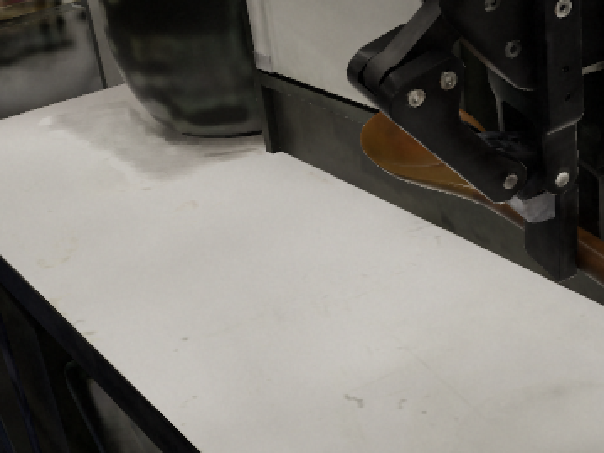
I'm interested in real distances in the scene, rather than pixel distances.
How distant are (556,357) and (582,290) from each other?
71 mm

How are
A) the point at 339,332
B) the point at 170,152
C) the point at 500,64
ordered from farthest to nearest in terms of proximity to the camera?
1. the point at 170,152
2. the point at 339,332
3. the point at 500,64

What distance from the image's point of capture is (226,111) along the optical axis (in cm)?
96.2

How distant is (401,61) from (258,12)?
61.6 centimetres

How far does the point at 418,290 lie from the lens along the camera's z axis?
67.9 centimetres

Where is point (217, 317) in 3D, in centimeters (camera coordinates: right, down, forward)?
(-5.5, 5.9, 68.5)

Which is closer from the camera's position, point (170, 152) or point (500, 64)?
point (500, 64)

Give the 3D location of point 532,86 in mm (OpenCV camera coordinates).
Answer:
(65, -39, 293)

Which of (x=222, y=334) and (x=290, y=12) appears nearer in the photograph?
(x=222, y=334)

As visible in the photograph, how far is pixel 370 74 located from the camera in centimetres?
28.2

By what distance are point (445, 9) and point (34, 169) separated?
2.577 ft

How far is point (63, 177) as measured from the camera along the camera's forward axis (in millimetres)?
968

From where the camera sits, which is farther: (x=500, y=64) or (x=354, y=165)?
(x=354, y=165)

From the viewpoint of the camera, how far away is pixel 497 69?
0.951 feet

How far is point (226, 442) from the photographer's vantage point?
0.56m

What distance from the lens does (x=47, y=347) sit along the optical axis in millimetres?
981

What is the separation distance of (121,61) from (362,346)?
0.48m

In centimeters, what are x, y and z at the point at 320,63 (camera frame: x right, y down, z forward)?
(1.4, -12.7, 81.2)

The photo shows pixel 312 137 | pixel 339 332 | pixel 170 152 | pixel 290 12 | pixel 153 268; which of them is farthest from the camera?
pixel 170 152

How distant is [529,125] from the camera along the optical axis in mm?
325

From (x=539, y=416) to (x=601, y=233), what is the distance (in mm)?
228

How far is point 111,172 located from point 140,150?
0.05m

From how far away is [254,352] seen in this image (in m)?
0.64
